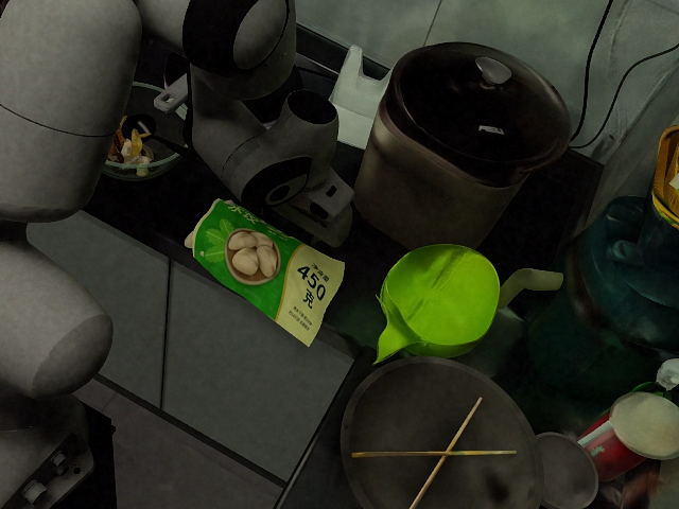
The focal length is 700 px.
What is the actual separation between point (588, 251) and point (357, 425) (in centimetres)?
42.4

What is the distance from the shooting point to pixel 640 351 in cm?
99.6

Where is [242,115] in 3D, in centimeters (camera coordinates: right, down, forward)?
(-13.3, -19.1, 95.4)

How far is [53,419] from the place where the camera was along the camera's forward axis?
788 millimetres

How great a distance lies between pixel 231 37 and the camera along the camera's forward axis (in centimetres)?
54.0

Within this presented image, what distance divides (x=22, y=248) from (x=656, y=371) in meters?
0.877

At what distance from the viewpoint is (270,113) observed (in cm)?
128.4

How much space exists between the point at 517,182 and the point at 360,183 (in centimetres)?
27.2

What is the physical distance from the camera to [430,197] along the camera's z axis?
1.105 m

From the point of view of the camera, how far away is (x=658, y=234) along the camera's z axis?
0.894 meters

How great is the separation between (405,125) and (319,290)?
11.50 inches

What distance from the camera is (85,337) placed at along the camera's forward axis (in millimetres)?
593

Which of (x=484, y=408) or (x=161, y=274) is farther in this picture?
(x=161, y=274)

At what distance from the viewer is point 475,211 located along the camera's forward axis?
1.088 meters

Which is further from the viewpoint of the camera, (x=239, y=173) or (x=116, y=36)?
(x=239, y=173)

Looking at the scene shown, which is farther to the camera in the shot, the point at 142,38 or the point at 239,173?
the point at 239,173

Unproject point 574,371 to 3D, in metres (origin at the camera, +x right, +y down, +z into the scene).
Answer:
(0.361, 0.180, 1.070)
